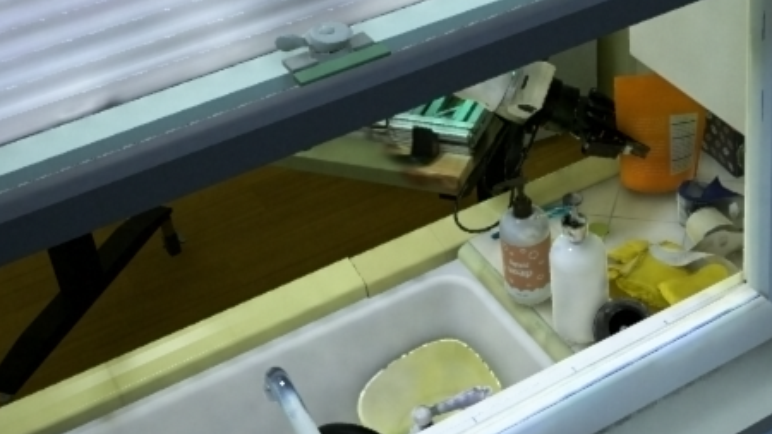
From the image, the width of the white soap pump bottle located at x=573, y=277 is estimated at 7 cm.
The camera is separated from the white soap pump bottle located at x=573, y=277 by 162 cm.
